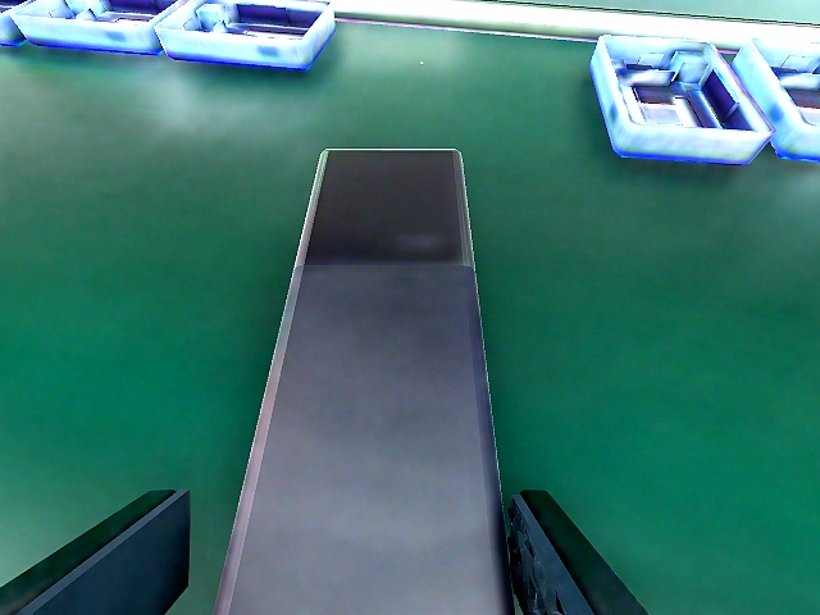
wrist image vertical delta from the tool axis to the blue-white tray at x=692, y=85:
Up 19.9 centimeters
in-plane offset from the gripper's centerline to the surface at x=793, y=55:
Right 26.9 centimeters, up 21.9 centimeters
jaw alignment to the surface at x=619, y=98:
Right 12.8 centimeters, up 16.6 centimeters
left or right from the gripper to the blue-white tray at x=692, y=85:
Right
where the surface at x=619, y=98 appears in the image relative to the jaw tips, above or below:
Above
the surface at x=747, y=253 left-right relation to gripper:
Right
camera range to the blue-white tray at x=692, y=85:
25.0 centimeters
